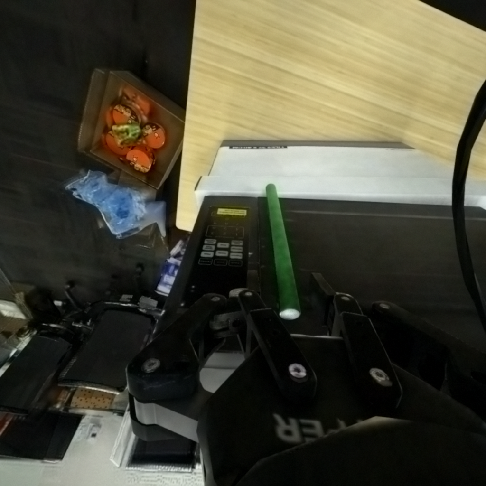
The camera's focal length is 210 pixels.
Question: How far is point (265, 271) displaced sideways from the gripper fingers? No need to be exact. Say it as you would aloud.
Answer: left: one centimetre

Question: How far is point (471, 234) displaced sideways from the gripper fingers? No need to be exact. Say it as you would aloud.
Answer: right: twenty-six centimetres

Question: How far is point (363, 256) displaced sideways from the gripper fingers? No need to be exact. Say it as you would aloud.
Answer: right: ten centimetres

Question: how far ahead along the gripper direction is point (471, 234)
No need to be exact. Say it as you would aloud.
Answer: twelve centimetres

Question: How far in the gripper's pointing direction does point (265, 271) lie beyond the fingertips? No need to be exact. Say it as you would aloud.
Answer: four centimetres

